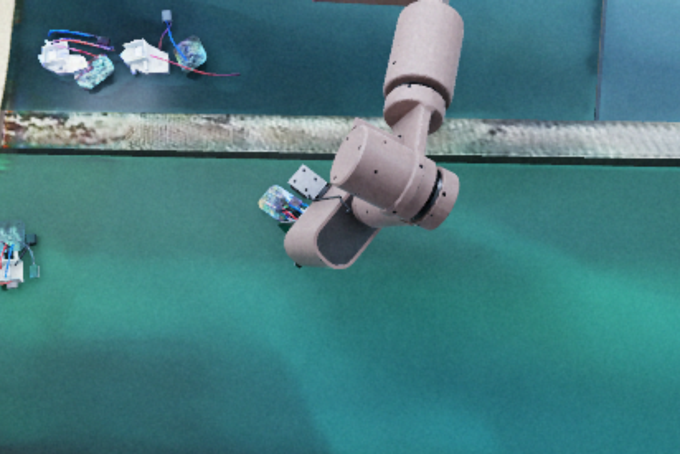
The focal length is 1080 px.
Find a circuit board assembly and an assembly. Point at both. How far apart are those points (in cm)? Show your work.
Circuit board assembly: pixel (276, 198), depth ≈ 133.6 cm
Assembly: pixel (55, 53), depth ≈ 138.8 cm
Gap in the image plane ≈ 34.3 cm
Depth gap = 138.8 - 133.6 = 5.2 cm
Straight-line distance = √(gap in the image plane² + depth gap²) = √(34.3² + 5.2²) = 34.7 cm
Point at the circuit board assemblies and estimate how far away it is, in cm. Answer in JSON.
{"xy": [193, 55], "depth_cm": 138.4}
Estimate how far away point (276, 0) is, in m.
1.424
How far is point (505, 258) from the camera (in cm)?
131.3
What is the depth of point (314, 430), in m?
1.248
